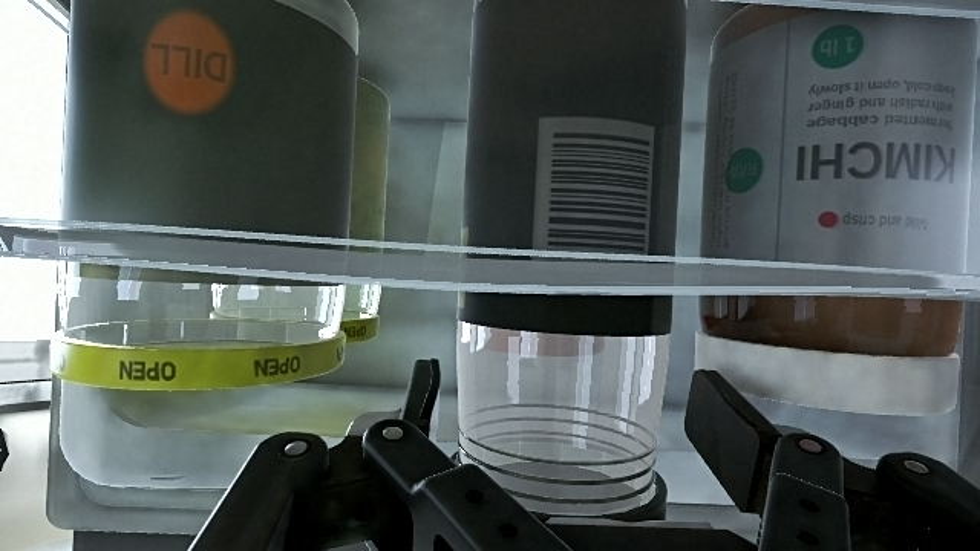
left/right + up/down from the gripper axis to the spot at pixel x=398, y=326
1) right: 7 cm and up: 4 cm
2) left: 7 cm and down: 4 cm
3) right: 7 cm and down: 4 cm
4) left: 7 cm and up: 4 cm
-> 2
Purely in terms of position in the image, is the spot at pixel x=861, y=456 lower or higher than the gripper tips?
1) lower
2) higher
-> 1
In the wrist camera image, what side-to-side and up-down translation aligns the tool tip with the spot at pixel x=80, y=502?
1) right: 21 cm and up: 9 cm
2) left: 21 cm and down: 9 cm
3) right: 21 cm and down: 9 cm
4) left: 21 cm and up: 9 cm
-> 2
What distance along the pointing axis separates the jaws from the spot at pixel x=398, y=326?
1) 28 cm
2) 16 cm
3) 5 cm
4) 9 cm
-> 2
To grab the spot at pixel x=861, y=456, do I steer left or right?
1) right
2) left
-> 1
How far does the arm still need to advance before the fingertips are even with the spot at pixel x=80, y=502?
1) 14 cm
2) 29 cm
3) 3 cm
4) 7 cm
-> 4
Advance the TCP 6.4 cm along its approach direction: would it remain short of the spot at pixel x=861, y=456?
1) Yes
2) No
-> 2
